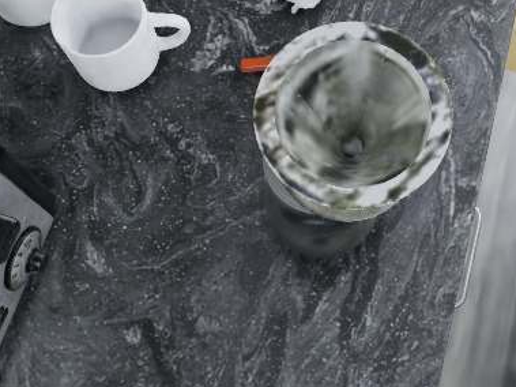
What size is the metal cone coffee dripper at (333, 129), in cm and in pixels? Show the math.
Actual span ≈ 12.2 cm
Edge pixels: (275, 174), (431, 57)
Span in the image = √((431 - 275)² + (174 - 57)²) = 195 px
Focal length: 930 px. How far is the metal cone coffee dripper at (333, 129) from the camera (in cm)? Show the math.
Depth = focal length · actual span / span in the image = 930 · 12.2 / 195 = 58.2 cm
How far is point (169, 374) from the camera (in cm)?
75.4
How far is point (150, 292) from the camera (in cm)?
77.8
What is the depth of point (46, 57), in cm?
85.5
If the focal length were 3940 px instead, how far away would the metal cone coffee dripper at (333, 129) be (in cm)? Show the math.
Depth = focal length · actual span / span in the image = 3940 · 12.2 / 195 = 246.5 cm
